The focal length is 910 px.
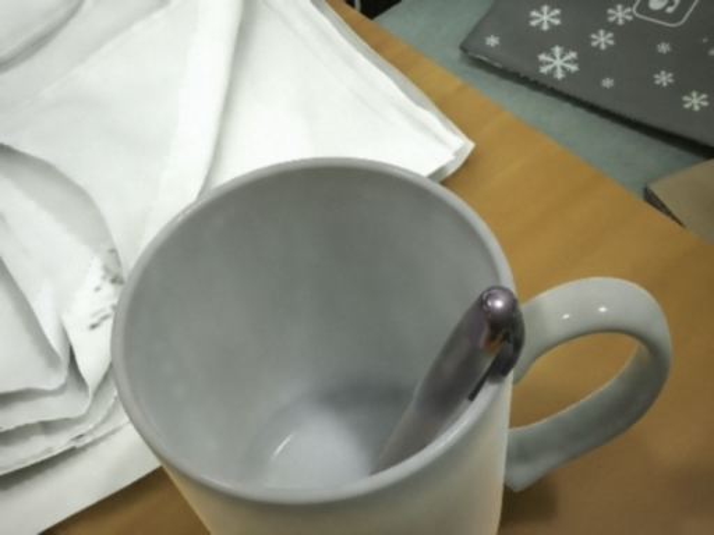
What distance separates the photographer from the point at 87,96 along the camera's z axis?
0.403 meters

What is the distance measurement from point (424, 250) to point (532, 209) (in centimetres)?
13.8

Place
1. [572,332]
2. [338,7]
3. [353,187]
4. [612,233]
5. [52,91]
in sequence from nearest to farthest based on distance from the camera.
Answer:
[572,332] < [353,187] < [612,233] < [52,91] < [338,7]

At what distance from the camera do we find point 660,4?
0.793 metres

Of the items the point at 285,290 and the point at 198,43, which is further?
the point at 198,43

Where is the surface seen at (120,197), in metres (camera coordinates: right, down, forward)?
(-0.086, -0.026, 0.331)

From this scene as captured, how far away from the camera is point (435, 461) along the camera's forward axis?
0.177m

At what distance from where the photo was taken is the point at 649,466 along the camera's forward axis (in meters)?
0.297

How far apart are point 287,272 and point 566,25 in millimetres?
621

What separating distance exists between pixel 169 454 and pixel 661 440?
183 mm

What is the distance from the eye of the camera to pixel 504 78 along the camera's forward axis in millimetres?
807

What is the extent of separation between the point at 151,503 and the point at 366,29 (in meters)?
0.245

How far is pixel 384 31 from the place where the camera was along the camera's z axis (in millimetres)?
436

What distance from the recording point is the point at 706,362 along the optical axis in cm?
31.6

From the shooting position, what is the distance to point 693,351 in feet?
1.046

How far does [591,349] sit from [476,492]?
0.128 meters

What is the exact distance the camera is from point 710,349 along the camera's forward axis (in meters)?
0.319

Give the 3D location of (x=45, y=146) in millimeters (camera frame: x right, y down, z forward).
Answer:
(-123, -47, 359)

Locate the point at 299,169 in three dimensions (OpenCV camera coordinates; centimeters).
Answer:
(-1.4, -2.4, 22.5)

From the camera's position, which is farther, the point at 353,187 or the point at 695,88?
the point at 695,88

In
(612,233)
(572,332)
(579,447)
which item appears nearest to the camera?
(572,332)

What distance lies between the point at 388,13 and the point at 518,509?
676mm
